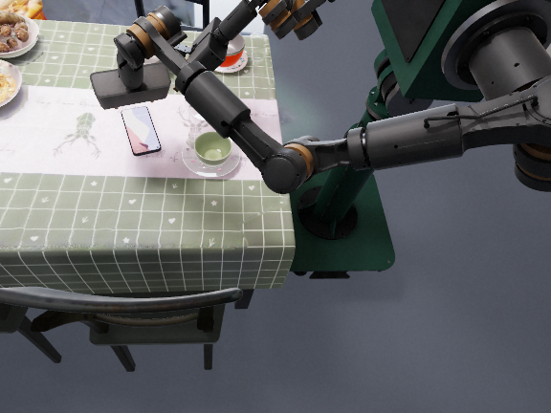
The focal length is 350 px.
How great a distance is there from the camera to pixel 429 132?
0.470 meters

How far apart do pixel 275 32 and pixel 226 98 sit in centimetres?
31.0

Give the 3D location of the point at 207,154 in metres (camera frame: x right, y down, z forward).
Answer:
(-0.173, -0.131, 0.876)

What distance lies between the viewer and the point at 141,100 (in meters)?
0.730

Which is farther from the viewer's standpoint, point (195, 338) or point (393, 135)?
point (195, 338)

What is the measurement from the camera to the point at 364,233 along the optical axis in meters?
1.421

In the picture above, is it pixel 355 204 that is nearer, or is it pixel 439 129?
pixel 439 129

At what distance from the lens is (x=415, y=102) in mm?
847

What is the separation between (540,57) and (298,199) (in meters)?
1.005

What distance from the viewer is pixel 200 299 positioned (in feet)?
1.923

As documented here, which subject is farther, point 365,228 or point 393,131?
point 365,228

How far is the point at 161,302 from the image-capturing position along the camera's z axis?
578 mm

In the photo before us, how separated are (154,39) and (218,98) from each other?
13.9cm

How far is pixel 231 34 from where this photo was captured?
757 millimetres

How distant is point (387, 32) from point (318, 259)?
0.806 m

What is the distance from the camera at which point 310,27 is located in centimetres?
98.9

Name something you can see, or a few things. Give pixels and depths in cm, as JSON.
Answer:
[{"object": "chair", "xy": [158, 314], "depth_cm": 95.7}, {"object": "smartphone", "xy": [137, 130], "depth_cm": 88.3}, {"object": "green bowl", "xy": [218, 153], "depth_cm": 88.4}]

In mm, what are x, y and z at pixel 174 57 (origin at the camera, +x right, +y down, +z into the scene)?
(-155, -228, 530)
